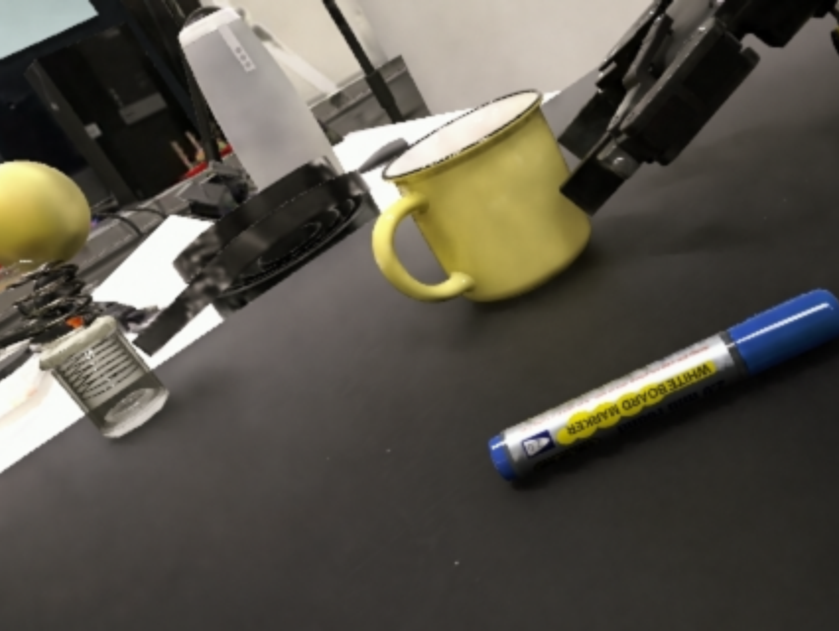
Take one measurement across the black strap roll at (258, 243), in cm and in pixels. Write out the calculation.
True span ≈ 22.6 cm
Endpoints: (165, 307), (360, 175)
Apparent span = √((360 - 165)² + (307 - 175)²) = 235 px
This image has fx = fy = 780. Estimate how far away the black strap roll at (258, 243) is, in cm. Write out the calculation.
Depth = focal length × true span / apparent span = 780 × 22.6 / 235 = 75.0 cm
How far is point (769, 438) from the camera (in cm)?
23.8
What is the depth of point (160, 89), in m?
1.844
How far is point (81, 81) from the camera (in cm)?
173.1
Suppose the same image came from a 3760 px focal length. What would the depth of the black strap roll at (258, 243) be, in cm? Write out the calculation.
Depth = focal length × true span / apparent span = 3760 × 22.6 / 235 = 361.6 cm
